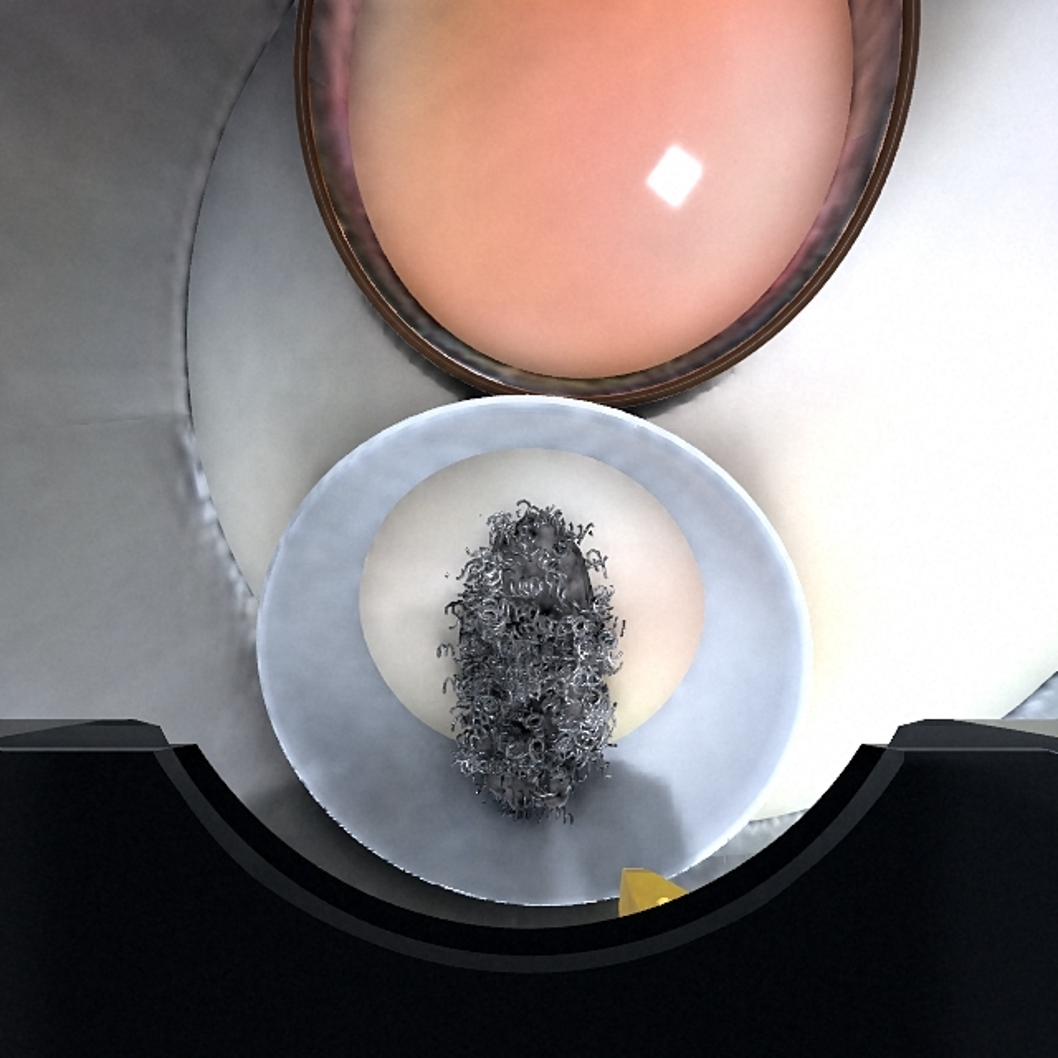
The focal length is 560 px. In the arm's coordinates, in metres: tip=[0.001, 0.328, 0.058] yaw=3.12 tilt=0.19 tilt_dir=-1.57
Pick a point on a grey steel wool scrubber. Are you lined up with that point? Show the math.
Grey steel wool scrubber: at (536, 731)
Going straight down, the gripper lands at: (492, 705)
Offset right in the picture ≈ 0.013 m
Offset up in the picture ≈ -0.008 m
Picture right, in the arm's axes = (cos(yaw), sin(yaw)) = (cos(3.12), sin(3.12)) = (-1.000, 0.022)
Picture up, in the arm's axes = (-sin(yaw), cos(yaw)) = (-0.022, -1.000)
Move = offset right × picture right + offset up × picture up = 0.013 × (-1.000, 0.022) + (-0.008) × (-0.022, -1.000) = (-0.013, 0.008) m
Target = tip + move = (0.001, 0.328) + (-0.013, 0.008) = (-0.012, 0.336) m
Length of the move = √((-0.013)² + 0.008²) = 0.015 m
Lined up (within 0.02 m)? 0.015 < 0.02, so yes
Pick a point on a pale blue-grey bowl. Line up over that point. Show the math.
Pale blue-grey bowl: at (764, 665)
Going straight down, the gripper lands at: (492, 705)
Offset right in the picture ≈ 0.074 m
Offset up in the picture ≈ 0.016 m
Picture right, in the arm's axes = (cos(yaw), sin(yaw)) = (cos(3.12), sin(3.12)) = (-1.000, 0.022)
Picture up, in the arm's axes = (-sin(yaw), cos(yaw)) = (-0.022, -1.000)
Move = offset right × picture right + offset up × picture up = 0.074 × (-1.000, 0.022) + 0.016 × (-0.022, -1.000) = (-0.074, -0.014) m
Target = tip + move = (0.001, 0.328) + (-0.074, -0.014) = (-0.073, 0.314) m
Length of the move = √((-0.074)² + (-0.014)²) = 0.075 m
Already lined up (within 0.02 m)? 0.075 ≥ 0.02, so no
